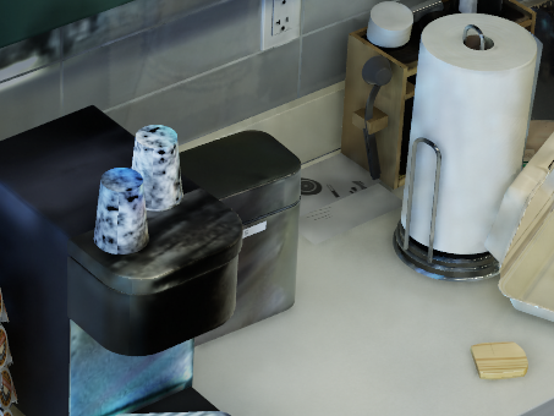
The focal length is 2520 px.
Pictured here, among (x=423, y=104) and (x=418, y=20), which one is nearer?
(x=423, y=104)

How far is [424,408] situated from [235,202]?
1.145 ft

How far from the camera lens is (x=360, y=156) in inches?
140.82

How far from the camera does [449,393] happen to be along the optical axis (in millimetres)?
3178

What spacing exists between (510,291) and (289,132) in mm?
419

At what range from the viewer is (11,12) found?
2.65m

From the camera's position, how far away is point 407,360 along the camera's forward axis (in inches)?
127.12

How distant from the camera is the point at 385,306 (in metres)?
3.32

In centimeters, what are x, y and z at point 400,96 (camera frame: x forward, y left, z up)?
(345.5, -16.9, 15.3)

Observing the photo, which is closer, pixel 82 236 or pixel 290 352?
pixel 82 236

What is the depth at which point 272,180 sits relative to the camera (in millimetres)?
3164

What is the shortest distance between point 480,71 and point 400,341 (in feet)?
1.20

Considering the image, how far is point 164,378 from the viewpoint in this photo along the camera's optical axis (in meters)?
3.08

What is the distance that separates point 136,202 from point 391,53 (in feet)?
2.50

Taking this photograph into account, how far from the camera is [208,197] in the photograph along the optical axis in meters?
2.94

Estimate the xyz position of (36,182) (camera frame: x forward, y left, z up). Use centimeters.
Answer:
(294.6, 28.2, 2.9)

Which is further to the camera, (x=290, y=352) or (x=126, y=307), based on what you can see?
(x=290, y=352)
